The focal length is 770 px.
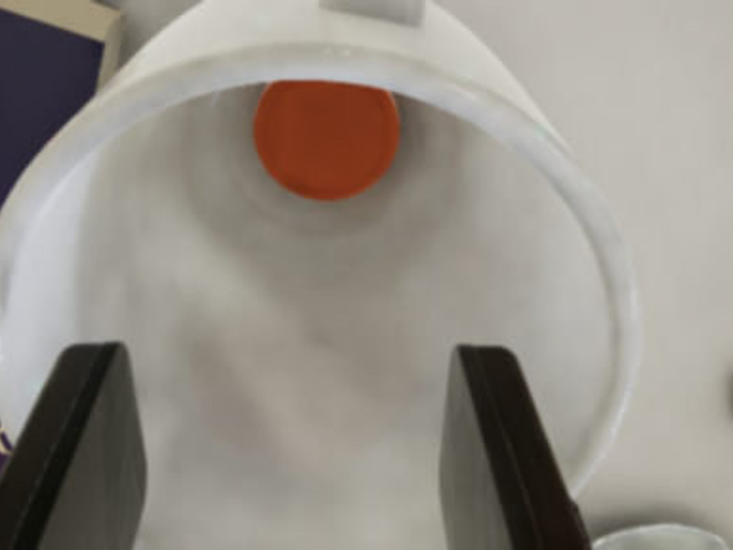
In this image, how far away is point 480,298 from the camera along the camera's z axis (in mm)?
154

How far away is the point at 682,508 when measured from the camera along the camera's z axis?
9.79 inches

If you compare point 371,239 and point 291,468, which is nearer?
point 291,468

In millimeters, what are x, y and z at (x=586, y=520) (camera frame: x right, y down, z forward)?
(70, 78, 250)

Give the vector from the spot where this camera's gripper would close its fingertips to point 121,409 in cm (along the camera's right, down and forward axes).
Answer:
(-1.7, -0.1, -0.9)

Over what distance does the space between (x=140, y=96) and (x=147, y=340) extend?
0.072m

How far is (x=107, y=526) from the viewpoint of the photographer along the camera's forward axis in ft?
0.237

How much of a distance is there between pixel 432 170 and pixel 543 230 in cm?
5.7

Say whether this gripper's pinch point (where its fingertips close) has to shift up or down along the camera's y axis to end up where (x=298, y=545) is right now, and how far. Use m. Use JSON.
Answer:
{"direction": "down", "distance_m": 0.028}

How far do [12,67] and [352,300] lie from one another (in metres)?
0.087

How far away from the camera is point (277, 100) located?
16.9 centimetres

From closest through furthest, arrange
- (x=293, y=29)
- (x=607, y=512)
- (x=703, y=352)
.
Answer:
(x=293, y=29), (x=703, y=352), (x=607, y=512)

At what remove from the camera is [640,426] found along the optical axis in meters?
0.232

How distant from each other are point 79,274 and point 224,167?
6.6 centimetres

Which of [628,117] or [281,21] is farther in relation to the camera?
[628,117]

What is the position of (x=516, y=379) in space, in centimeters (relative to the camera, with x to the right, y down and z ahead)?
(1.4, 1.0, 7.5)

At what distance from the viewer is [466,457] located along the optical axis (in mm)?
74

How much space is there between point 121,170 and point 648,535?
0.650ft

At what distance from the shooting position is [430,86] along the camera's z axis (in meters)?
0.079

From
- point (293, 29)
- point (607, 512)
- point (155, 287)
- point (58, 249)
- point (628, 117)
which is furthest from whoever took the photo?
point (607, 512)

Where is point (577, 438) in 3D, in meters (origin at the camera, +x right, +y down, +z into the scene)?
(0.028, 0.022, 0.105)

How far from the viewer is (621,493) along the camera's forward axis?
24.5 centimetres

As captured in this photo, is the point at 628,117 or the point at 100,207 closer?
the point at 100,207

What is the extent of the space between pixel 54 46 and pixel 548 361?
0.349 ft

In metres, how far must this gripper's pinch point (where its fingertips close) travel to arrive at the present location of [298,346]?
0.082

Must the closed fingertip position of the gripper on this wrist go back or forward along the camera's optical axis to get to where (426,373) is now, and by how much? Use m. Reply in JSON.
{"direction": "forward", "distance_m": 0.065}

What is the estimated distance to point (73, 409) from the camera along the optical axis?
0.068 metres
